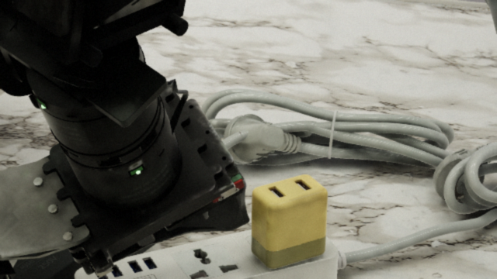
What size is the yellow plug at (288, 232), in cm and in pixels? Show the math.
Actual span ≈ 5.2 cm
Edge pixels: (288, 264), (290, 178)
Span in the image = √((290 - 288)² + (264 - 178)²) = 86 px
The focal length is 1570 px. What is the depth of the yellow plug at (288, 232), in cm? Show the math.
Distance = focal length × actual span / span in the image = 1570 × 5.2 / 86 = 94.9 cm
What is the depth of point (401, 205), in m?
1.071
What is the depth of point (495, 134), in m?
1.164
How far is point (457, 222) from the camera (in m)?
1.021
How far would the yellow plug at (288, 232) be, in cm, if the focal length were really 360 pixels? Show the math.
Distance = focal length × actual span / span in the image = 360 × 5.2 / 86 = 21.8 cm
